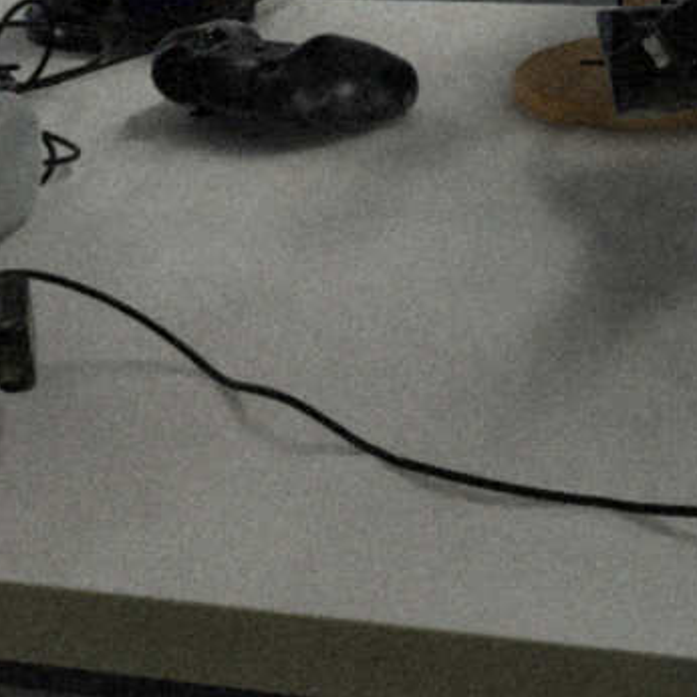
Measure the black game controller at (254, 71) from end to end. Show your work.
Real size: about 15.7 cm
Edges: (151, 63), (418, 85)
Apparent size = sqrt((418 - 151)^2 + (85 - 63)^2) = 268 px
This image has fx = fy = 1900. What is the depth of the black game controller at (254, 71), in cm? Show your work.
Distance from the camera = focal length * real size / apparent size = 1900 * 15.7 / 268 = 111.3 cm
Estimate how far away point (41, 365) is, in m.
0.82
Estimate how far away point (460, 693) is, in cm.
62.6
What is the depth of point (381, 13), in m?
1.35
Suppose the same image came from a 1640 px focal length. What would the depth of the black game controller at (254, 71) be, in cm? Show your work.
Distance from the camera = focal length * real size / apparent size = 1640 * 15.7 / 268 = 96.1 cm
